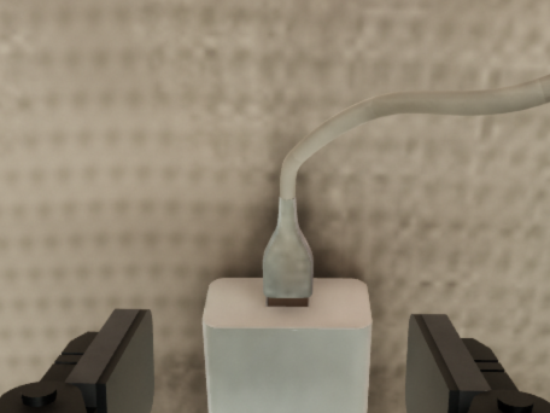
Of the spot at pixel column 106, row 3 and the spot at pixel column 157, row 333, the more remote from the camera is the spot at pixel column 157, row 333.
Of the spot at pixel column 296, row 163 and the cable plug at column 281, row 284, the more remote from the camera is the cable plug at column 281, row 284.
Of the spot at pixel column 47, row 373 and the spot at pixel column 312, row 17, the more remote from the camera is the spot at pixel column 312, row 17.
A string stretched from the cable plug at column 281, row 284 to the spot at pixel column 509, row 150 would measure 7.6cm.
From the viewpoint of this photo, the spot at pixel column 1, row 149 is 22.4cm away.
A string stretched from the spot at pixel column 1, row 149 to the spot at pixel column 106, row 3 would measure 5.5cm.
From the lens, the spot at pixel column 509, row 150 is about 21.9cm away.
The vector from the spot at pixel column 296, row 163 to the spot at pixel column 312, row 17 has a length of 4.4cm.
